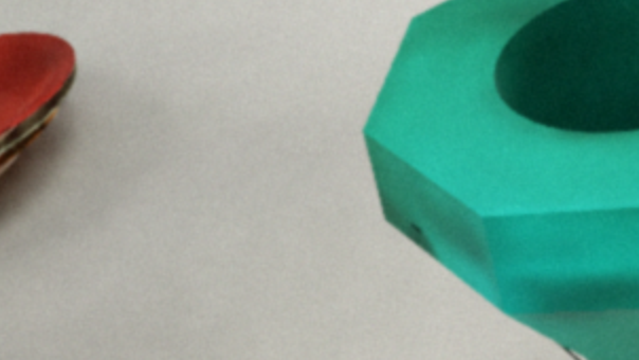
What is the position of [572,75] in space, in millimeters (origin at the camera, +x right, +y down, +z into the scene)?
(65, -27, 412)

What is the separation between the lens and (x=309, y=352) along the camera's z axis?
0.661m

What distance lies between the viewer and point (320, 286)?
0.695m

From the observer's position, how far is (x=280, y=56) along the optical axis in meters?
0.877

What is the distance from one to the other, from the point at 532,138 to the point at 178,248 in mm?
413

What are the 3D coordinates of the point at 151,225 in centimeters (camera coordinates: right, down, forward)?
(-7.9, 2.1, 77.3)

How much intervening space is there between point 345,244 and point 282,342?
0.064 m

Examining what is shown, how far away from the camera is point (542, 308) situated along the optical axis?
345 millimetres

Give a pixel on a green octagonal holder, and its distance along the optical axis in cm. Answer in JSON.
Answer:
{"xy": [591, 187], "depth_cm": 33.3}

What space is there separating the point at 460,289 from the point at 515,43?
283 millimetres

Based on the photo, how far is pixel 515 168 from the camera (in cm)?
34.7

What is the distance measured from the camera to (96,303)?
732 millimetres

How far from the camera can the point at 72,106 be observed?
2.932 ft

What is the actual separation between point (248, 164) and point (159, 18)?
194 millimetres

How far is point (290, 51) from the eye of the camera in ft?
2.879
